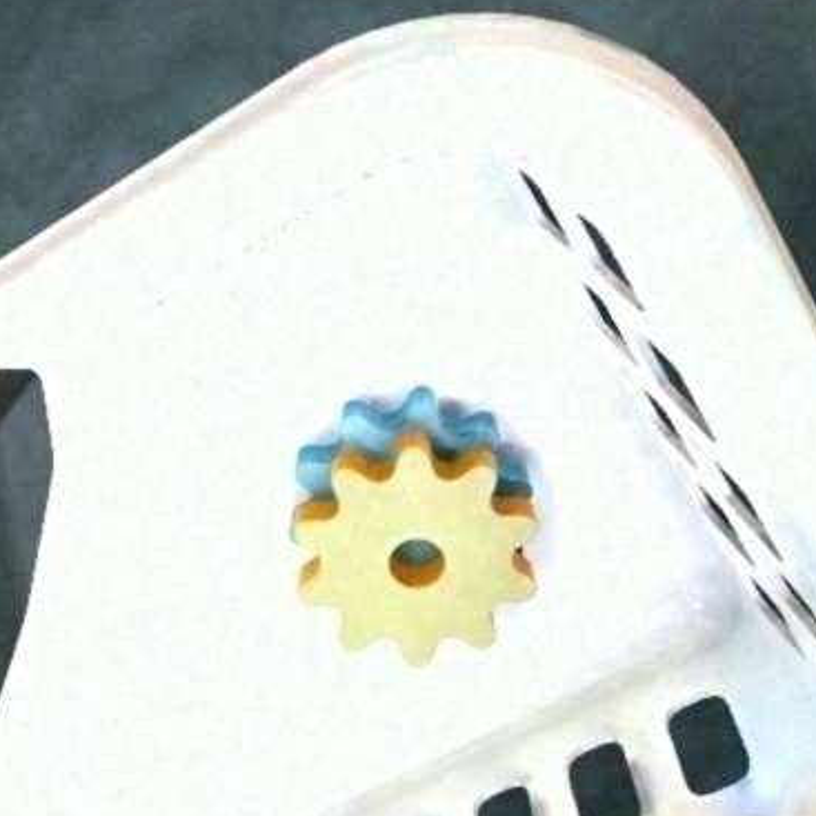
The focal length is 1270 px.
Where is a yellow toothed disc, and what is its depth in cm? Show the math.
Position in the image: (448, 499)
Endpoints: (309, 550), (515, 550)
Apparent size = 515 − 309 = 206 px
True size ≈ 4.4 cm
Distance = focal length × true size / apparent size = 1270 × 4.4 / 206 = 27.1 cm
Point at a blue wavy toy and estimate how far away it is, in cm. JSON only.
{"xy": [314, 463], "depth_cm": 27.7}
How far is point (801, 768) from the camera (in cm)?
26.1
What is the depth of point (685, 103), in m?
0.159
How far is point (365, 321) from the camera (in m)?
0.276
